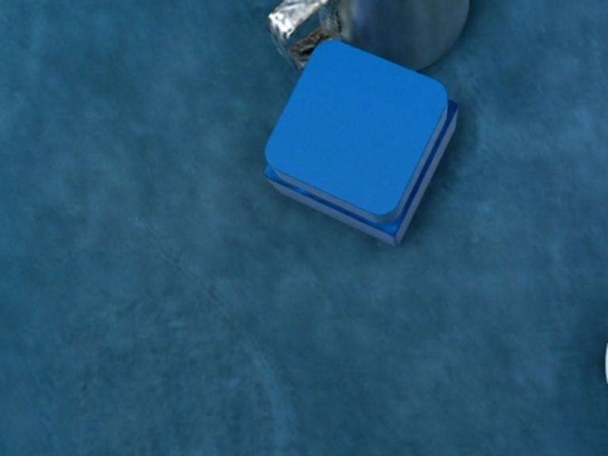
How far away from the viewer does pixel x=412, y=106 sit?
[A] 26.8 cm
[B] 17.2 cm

[A] 26.8 cm

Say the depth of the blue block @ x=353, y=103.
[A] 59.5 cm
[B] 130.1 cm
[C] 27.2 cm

[C] 27.2 cm

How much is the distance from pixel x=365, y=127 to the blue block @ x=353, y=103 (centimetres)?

1.1 cm

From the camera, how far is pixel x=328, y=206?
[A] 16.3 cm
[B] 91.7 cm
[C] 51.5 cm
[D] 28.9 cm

[D] 28.9 cm

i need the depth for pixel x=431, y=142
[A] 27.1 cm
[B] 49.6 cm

[A] 27.1 cm

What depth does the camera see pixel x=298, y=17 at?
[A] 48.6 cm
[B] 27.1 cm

[B] 27.1 cm

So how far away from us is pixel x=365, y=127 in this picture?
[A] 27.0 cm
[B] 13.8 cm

[A] 27.0 cm

